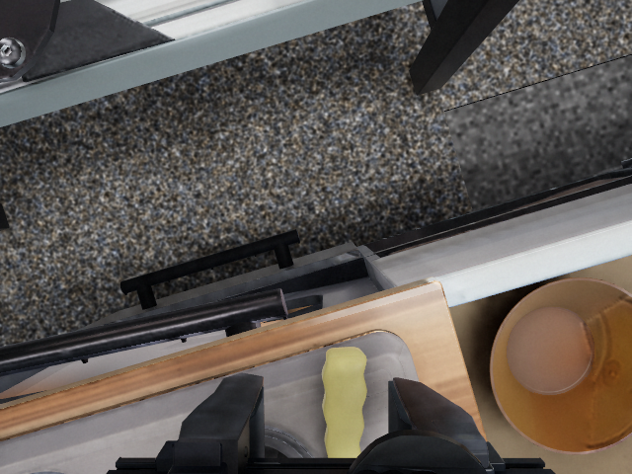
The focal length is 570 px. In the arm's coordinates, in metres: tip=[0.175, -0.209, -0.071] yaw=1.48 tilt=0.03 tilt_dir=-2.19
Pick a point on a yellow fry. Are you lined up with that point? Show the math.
Yellow fry: at (354, 391)
Going straight down, the gripper lands at: (327, 393)
Gap right in the image ≈ 0.009 m
Gap up in the image ≈ 0.002 m
Image right, in the arm's axes = (cos(yaw), sin(yaw)) = (cos(1.48), sin(1.48)) = (0.091, 0.996)
Image up, in the arm's axes = (-sin(yaw), cos(yaw)) = (-0.996, 0.091)
Move = gap right · image right + gap up · image up = 0.009 · (0.091, 0.996) + 0.002 · (-0.996, 0.091) = (-0.001, 0.009) m
New position = tip + move = (0.175, -0.209) + (-0.001, 0.009) = (0.174, -0.200) m
Length of the move = √((-0.001)² + 0.009²) = 0.009 m
Lined up (within 0.02 m)? 0.009 < 0.02, so yes
